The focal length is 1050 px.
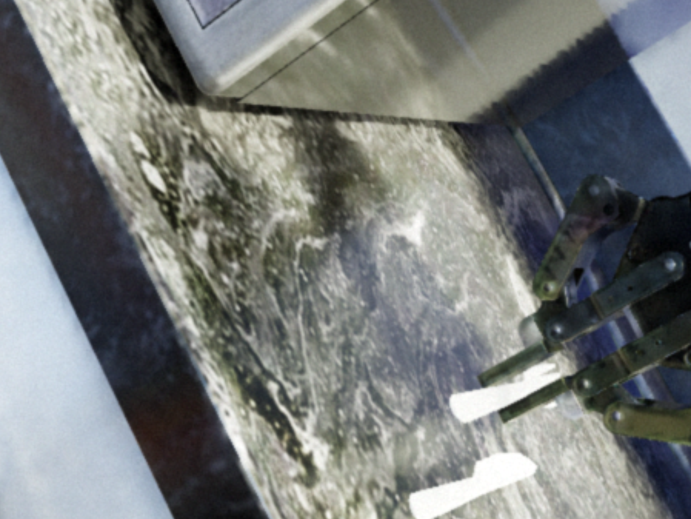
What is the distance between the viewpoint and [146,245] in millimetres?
386

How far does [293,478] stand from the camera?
0.388m

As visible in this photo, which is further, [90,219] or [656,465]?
[656,465]

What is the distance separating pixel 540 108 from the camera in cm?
81.2

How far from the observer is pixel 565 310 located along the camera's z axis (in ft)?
1.497

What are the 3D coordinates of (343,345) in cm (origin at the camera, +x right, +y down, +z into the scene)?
(-0.1, 3.8, 46.8)

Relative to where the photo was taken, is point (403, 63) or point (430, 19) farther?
point (403, 63)

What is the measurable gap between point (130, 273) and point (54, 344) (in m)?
0.061

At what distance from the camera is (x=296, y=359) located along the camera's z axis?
16.93 inches

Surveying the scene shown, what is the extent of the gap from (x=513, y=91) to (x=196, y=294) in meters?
0.378

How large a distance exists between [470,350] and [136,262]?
24.9 cm

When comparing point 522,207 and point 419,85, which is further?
point 522,207

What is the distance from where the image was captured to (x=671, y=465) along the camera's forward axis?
776mm

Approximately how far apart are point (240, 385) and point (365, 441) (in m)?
0.076

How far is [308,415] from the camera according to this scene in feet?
1.369

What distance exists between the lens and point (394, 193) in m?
0.604

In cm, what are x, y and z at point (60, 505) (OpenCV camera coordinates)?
(-11.4, 9.9, 42.9)
